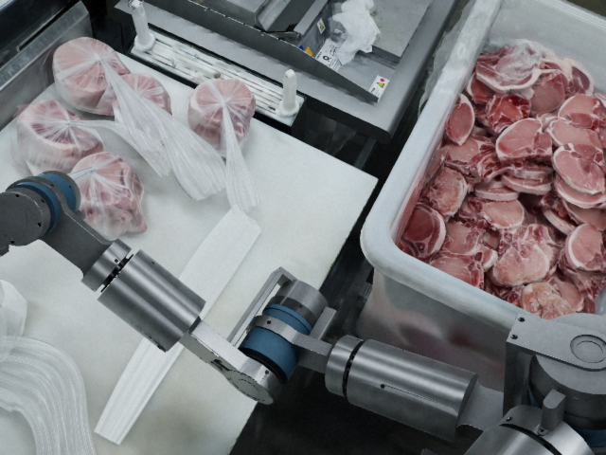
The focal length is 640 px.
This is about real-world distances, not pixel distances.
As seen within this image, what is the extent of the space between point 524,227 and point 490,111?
27.8cm

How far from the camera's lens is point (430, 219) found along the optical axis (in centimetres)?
139.0

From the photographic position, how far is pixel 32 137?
1.051m

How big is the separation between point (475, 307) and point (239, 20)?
0.732m

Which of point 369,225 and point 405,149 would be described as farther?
point 405,149

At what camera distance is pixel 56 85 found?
120.7cm

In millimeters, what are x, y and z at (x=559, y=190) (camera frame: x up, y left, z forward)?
(79, -539, 1352)

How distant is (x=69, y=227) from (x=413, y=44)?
991mm

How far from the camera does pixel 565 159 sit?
4.449ft

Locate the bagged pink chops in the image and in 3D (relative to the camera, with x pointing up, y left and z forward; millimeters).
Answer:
(98, 73), at (274, 364, 1144)

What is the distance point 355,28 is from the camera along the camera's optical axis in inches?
52.43

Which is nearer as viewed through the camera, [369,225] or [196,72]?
[369,225]

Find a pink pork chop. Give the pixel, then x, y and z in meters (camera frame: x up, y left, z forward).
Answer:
(584, 236), at (-0.019, -0.593, 1.351)

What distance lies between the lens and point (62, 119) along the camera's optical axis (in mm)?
1068

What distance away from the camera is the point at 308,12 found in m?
1.296

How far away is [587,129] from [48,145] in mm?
1089

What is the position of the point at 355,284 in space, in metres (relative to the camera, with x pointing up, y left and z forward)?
(-0.134, -0.123, 1.499)

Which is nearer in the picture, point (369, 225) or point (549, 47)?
point (369, 225)

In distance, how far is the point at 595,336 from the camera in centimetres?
52.5
